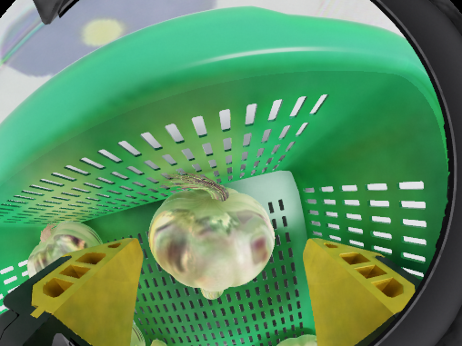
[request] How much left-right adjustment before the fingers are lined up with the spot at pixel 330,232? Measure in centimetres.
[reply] Roughly 6 centimeters to the right for the spot at pixel 330,232.
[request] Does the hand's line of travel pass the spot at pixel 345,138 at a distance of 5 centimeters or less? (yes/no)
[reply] no
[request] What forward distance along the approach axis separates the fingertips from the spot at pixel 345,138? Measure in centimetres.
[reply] Something like 1 centimeter.
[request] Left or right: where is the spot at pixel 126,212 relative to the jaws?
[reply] The spot at pixel 126,212? left.
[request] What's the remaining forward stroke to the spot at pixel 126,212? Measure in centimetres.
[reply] Close to 4 centimeters.
